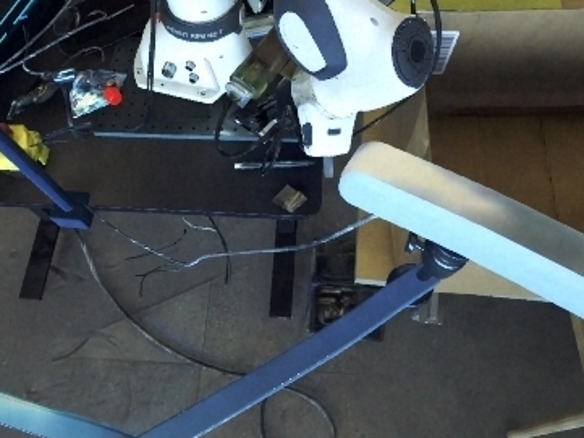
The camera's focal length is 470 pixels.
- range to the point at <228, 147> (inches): 33.3
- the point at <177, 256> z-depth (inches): 63.0
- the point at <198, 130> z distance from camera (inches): 33.4
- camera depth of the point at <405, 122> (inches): 29.6
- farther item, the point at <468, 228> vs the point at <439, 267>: point at <439, 267>
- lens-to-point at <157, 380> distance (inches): 56.5
